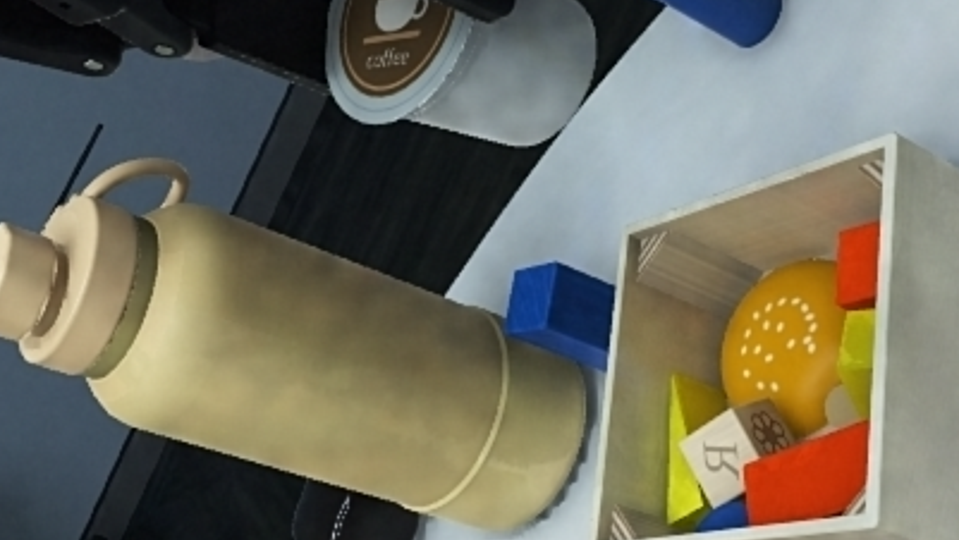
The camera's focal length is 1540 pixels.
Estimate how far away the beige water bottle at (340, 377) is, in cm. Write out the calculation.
Actual span ≈ 9.0 cm
Endpoints: (306, 477), (377, 272)
Span in pixels = √((377 − 306)² + (477 − 272)²) = 217 px
Depth = focal length × actual span / span in pixels = 1540 × 9.0 / 217 = 63.9 cm
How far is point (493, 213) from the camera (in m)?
2.193
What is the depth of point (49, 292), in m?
0.559
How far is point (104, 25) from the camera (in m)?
0.317
